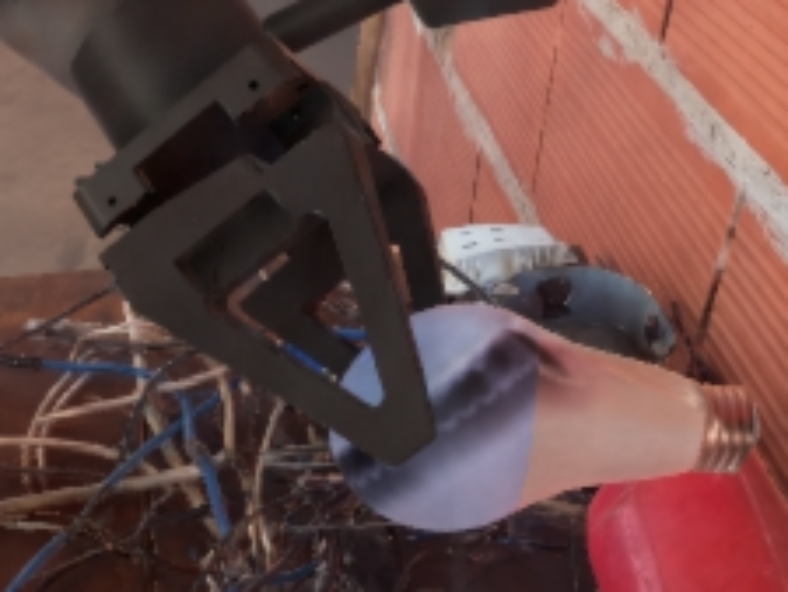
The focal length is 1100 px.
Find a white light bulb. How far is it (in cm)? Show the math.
Position in the image: (611, 415)
Endpoints: (519, 315), (557, 493)
Span in the image = sqrt((557 - 519)**2 + (493 - 315)**2) = 182 px
Actual span ~ 4.8 cm
Distance = focal length * actual span / span in the image = 1100 * 4.8 / 182 = 29.0 cm
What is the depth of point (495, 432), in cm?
26.9
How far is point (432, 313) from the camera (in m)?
0.286
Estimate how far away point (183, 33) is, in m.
0.279
